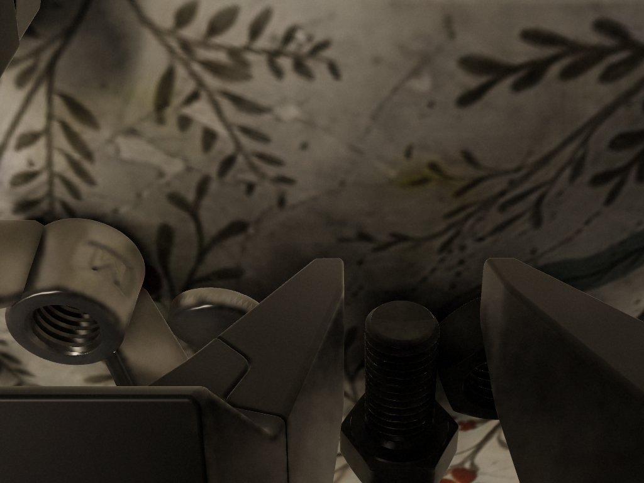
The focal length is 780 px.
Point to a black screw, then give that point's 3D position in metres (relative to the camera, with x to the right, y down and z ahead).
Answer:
[405, 367], at (0.014, 0.021, 0.129)

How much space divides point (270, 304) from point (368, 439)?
0.204 feet

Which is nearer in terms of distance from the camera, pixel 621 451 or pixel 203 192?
pixel 621 451

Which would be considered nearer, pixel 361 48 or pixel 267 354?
pixel 267 354

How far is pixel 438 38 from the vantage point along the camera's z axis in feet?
0.341

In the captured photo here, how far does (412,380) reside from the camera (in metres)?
0.131

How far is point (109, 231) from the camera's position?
0.405 feet

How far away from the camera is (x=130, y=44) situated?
0.105 m

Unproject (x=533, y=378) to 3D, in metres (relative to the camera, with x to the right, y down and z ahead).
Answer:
(0.024, 0.016, 0.088)

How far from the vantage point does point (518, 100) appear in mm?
110

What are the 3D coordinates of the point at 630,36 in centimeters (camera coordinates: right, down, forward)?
(4.1, -2.7, 10.3)

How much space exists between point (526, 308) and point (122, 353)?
0.213ft

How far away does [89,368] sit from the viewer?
0.152 meters

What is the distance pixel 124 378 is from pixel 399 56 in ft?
0.211

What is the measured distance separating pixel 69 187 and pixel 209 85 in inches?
1.19

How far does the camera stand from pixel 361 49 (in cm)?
10.5

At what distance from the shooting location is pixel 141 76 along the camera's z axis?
0.108 m

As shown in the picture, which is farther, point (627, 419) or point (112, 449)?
point (627, 419)
